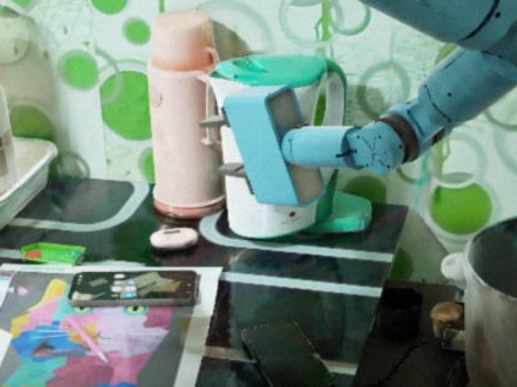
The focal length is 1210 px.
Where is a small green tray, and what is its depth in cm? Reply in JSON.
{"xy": [49, 257], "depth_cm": 168.8}
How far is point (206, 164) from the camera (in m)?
1.75
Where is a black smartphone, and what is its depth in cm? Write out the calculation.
Position in the image: (161, 292)
Edges: (69, 289), (196, 287)
Size in the image = √((196 − 69)² + (289 − 287)²) = 127 px
True size ≈ 16.6 cm
Depth = focal length × true size ÷ size in the image = 1210 × 16.6 ÷ 127 = 158.2 cm
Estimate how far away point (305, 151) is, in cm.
137.5
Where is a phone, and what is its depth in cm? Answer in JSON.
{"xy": [288, 359], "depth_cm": 142.3}
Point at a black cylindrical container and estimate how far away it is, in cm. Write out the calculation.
Position in the image: (397, 301)
Edges: (396, 341), (403, 286)
Size in the image = √((403 − 396)² + (341 − 286)²) = 55 px
True size ≈ 8.2 cm
Depth = focal length × true size ÷ size in the image = 1210 × 8.2 ÷ 55 = 180.4 cm
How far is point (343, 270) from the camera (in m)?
1.63
